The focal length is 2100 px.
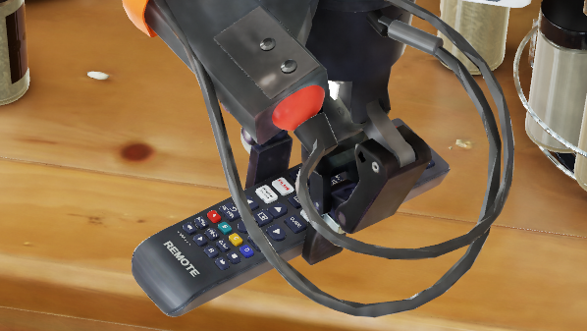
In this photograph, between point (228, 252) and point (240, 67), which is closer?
point (240, 67)

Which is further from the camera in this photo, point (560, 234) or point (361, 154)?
point (560, 234)

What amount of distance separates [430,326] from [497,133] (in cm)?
28.0

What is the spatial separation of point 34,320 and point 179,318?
136 mm

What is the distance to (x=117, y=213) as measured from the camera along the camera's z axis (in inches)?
47.45

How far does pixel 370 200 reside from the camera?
964 mm

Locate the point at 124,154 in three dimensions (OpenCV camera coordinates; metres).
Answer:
(-0.100, -0.006, 1.244)

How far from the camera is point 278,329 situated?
116.6cm

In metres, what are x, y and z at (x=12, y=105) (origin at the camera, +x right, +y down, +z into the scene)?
(-0.171, -0.036, 1.275)

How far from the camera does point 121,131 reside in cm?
126.1

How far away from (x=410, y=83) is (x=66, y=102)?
0.699 feet

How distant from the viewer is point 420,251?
824mm

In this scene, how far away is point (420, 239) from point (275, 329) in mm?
101

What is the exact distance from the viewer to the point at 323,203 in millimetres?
998

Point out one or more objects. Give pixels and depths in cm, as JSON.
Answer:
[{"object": "spice rack", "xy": [565, 158], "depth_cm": 124.6}, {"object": "black remote", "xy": [178, 254], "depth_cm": 101.3}]

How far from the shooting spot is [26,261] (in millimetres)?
1174

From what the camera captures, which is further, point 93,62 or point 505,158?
point 93,62

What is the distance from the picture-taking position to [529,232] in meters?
1.205
